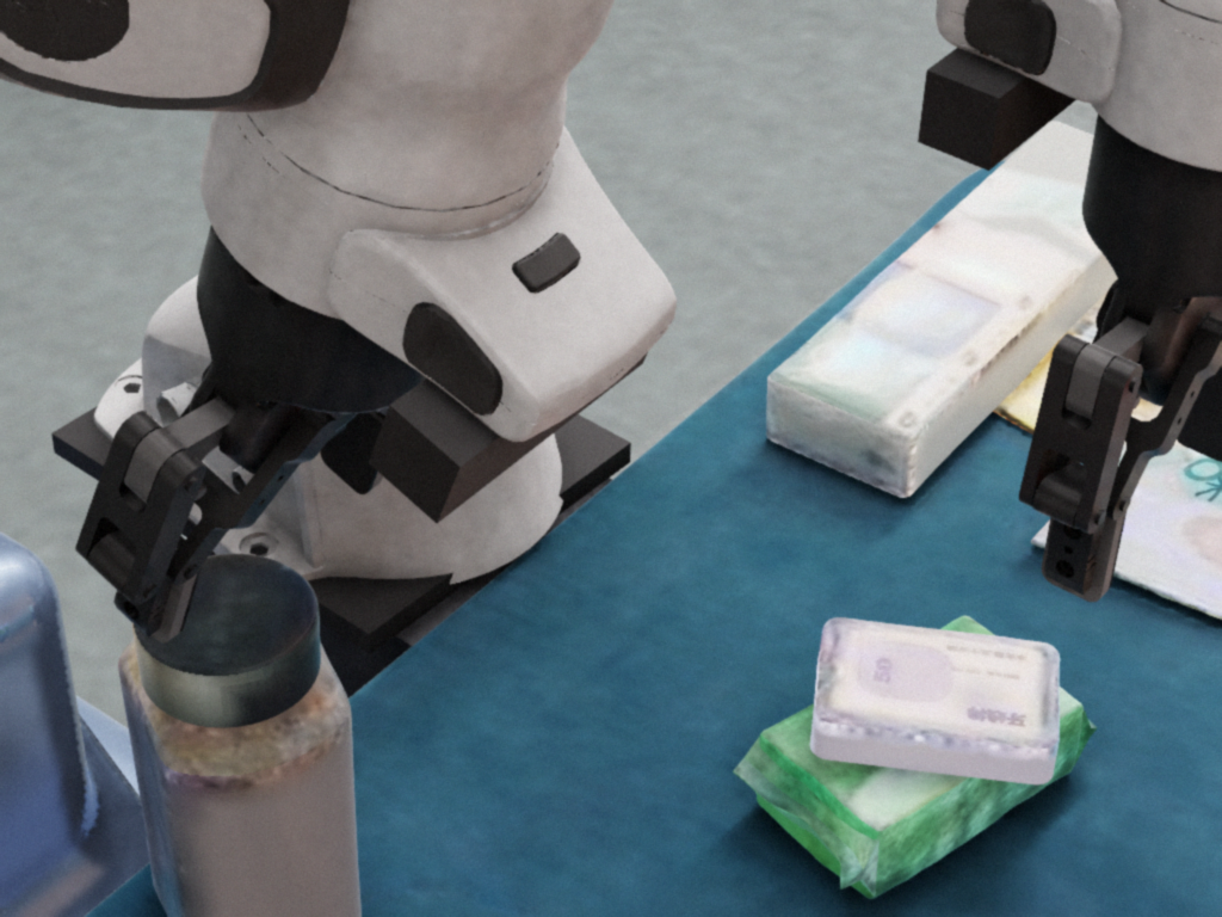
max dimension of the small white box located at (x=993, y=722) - 92 mm
